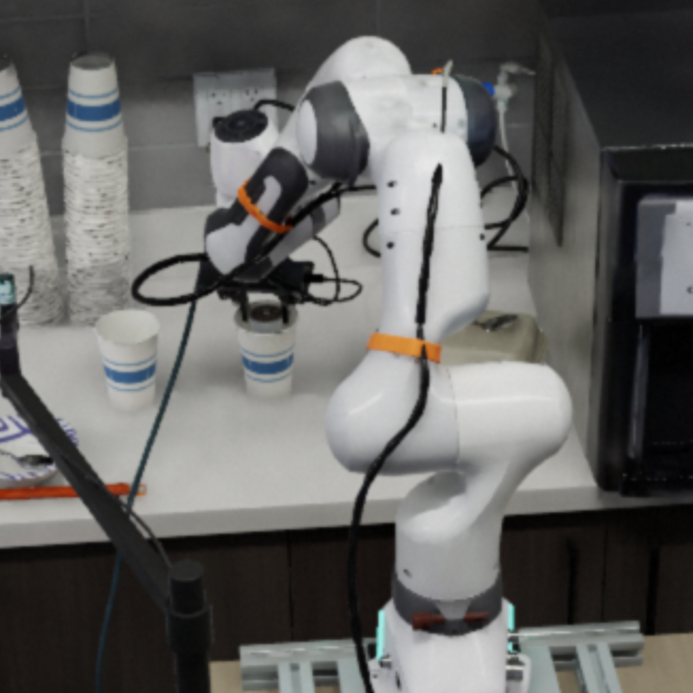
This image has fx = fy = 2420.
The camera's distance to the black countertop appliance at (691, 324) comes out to 3.0m.
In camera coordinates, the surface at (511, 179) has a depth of 3.5m.
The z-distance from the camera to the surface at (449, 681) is 2.6m.
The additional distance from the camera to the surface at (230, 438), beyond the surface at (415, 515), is 0.6m.
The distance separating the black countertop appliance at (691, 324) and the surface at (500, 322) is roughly 0.3m.
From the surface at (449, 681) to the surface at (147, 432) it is 0.8m.
